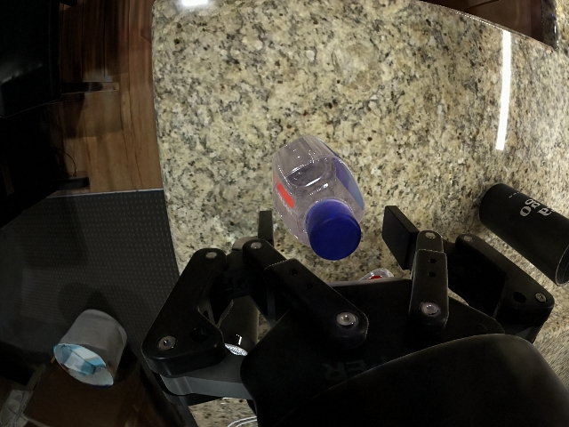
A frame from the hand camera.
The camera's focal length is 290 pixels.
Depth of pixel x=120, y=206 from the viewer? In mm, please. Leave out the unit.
1295
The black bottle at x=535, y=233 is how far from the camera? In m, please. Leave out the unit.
0.247
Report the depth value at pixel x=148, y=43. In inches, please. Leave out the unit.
39.9
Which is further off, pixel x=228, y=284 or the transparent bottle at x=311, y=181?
transparent bottle at x=311, y=181
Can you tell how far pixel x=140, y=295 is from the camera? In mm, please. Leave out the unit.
1507
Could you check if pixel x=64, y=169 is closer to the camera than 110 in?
yes
